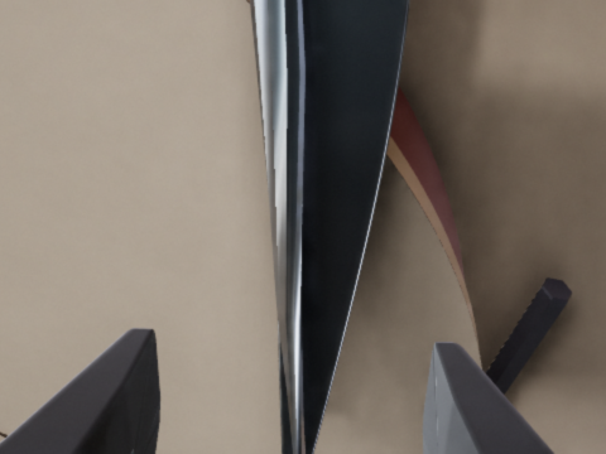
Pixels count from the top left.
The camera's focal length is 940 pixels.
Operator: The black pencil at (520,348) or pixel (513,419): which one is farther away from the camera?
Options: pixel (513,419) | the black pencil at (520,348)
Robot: the black pencil at (520,348)
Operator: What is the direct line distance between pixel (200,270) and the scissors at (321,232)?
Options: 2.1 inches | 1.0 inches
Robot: 1.0 inches
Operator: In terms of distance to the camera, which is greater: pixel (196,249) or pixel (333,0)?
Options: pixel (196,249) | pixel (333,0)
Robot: pixel (196,249)
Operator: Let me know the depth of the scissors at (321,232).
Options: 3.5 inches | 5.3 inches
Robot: 5.3 inches
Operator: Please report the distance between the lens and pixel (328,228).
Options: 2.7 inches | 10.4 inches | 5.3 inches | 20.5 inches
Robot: 5.3 inches
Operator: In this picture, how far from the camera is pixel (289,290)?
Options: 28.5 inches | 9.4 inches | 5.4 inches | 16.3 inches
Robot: 5.4 inches
